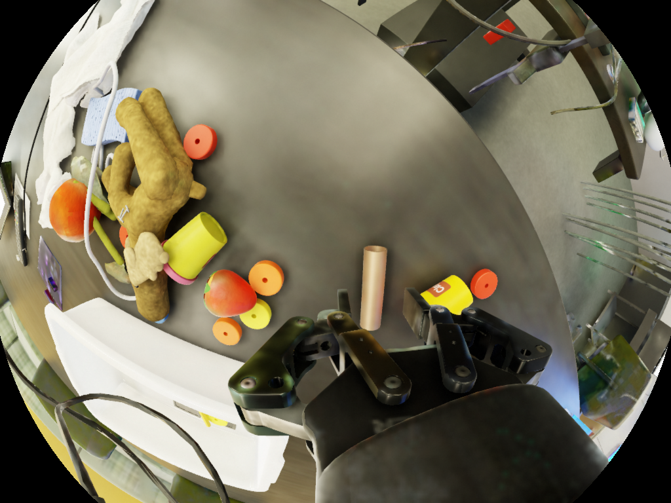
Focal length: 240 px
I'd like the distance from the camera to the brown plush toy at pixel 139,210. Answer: The depth is 0.155 m.
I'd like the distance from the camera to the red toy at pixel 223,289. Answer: The depth is 0.191 m.
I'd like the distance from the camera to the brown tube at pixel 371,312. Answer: The depth is 0.221 m.
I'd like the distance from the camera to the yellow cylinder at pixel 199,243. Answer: The depth is 0.180 m.
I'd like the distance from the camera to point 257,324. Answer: The depth is 0.234 m.
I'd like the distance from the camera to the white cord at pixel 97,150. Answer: The depth is 0.132 m.
